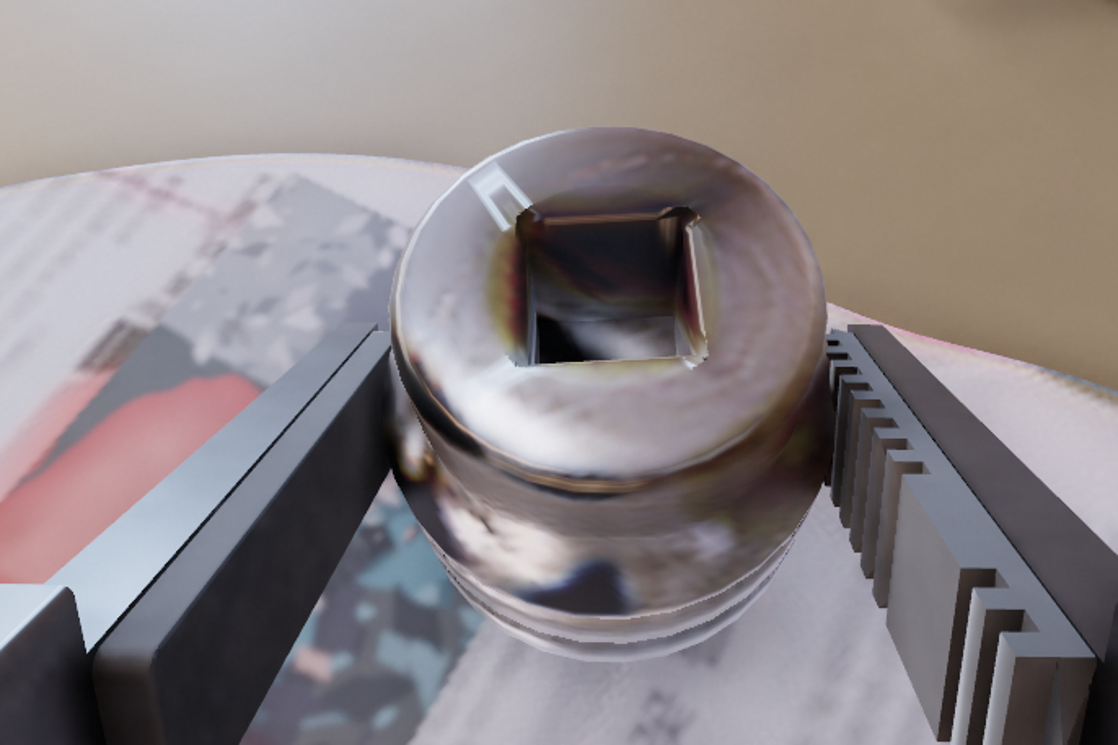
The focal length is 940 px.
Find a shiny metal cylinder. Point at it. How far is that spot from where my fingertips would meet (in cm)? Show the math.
Where the fingertips would meet: at (611, 382), depth ≈ 9.9 cm
Shiny metal cylinder: at (682, 328), depth ≈ 8.3 cm
Forward = object depth - fingertip depth = 8.3 - 9.9 = -1.6 cm
Right of the fingertips ≈ 0.6 cm
Down from the fingertips ≈ -0.5 cm
Total distance = √(forward² + right² + down²) = √((-1.6)² + 0.6² + (-0.5)²) = 1.8 cm
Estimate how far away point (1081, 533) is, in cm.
5.6
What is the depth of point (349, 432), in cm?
7.8
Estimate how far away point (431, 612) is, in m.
0.121
